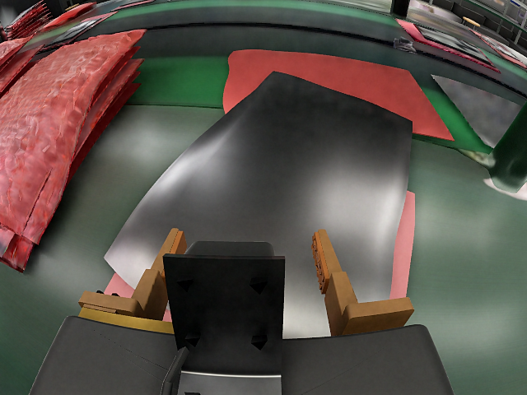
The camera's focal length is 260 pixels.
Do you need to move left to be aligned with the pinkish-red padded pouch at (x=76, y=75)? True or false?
true
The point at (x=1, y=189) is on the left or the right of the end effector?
left
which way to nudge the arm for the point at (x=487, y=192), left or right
right
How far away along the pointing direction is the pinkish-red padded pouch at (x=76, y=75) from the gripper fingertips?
~5.5 in
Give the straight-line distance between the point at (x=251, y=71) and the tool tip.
~10.3 in
